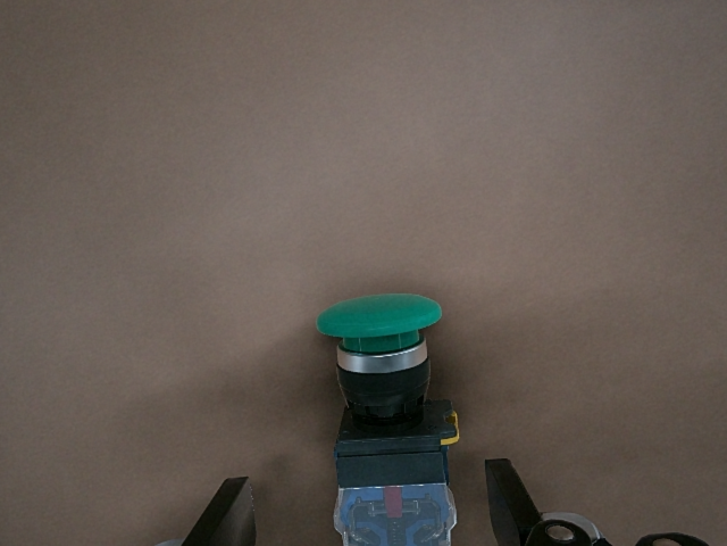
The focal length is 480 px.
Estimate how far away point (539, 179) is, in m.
0.164
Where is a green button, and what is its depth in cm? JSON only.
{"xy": [387, 370], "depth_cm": 13.7}
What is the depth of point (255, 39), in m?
0.167
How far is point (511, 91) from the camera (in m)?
0.163
